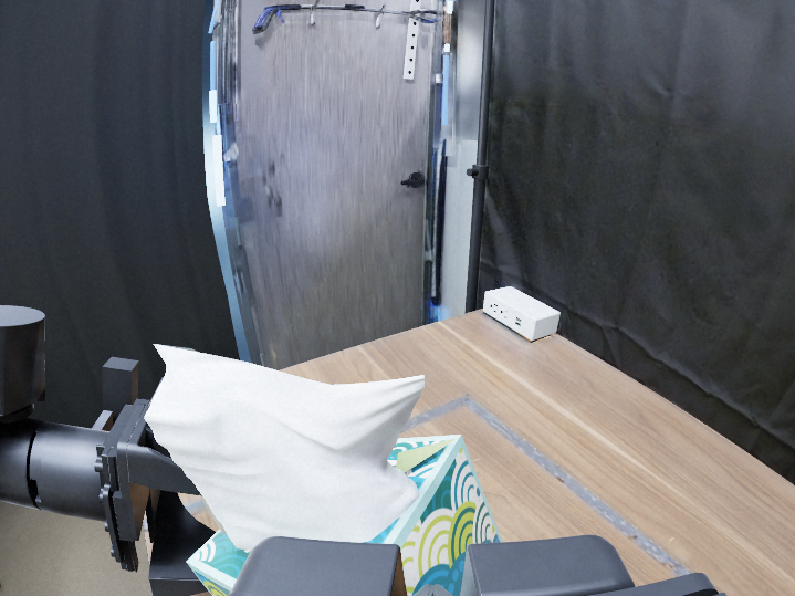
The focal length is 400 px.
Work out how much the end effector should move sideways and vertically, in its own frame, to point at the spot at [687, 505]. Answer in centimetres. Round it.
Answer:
Right 31 centimetres and down 16 centimetres
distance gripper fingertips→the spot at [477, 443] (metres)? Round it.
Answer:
0.36 metres
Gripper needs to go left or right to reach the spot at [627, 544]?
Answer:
Right
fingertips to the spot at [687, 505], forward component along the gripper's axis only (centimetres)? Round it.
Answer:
22 centimetres
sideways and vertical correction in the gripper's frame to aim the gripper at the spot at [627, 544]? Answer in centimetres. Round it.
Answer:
Right 21 centimetres and down 17 centimetres
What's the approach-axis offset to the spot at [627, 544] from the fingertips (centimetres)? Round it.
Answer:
18 centimetres
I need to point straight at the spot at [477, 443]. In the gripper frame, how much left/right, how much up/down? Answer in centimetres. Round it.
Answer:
Right 6 centimetres and down 12 centimetres
